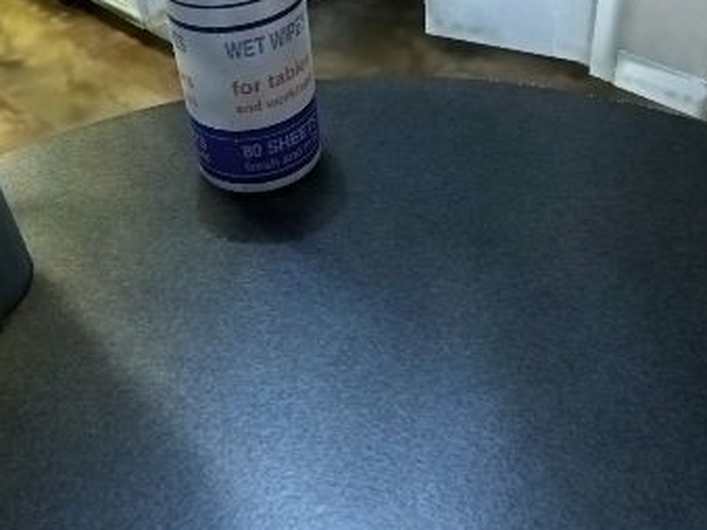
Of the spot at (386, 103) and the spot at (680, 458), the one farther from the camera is the spot at (386, 103).
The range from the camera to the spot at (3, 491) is 0.51 m.
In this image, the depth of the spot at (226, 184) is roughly 0.70 m.
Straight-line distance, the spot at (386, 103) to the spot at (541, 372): 0.33 m.
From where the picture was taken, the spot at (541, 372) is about 0.55 m away.
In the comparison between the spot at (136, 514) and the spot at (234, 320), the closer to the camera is the spot at (136, 514).
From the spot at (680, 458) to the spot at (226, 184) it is 0.39 m.
